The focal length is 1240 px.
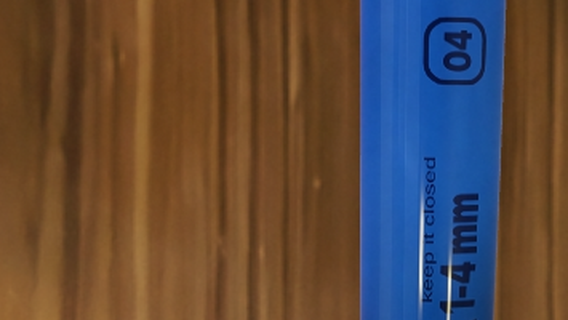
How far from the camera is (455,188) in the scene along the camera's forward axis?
15.3 cm

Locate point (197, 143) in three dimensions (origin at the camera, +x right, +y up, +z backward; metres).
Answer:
(-0.018, 0.004, -0.263)

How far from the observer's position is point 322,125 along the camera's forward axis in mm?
265

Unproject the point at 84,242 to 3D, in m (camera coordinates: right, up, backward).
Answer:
(-0.043, -0.018, -0.262)

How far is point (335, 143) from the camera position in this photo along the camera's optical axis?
265 millimetres

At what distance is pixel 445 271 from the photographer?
153 millimetres

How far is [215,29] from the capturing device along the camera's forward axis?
0.263 m

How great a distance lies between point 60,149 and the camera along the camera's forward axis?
10.30 inches

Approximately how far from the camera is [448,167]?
15.2cm

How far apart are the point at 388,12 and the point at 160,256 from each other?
12.4 centimetres

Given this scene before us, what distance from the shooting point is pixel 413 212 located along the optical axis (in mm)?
153

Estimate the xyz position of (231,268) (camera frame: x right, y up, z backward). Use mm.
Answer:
(-11, -23, -265)

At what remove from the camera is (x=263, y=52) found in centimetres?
26.4
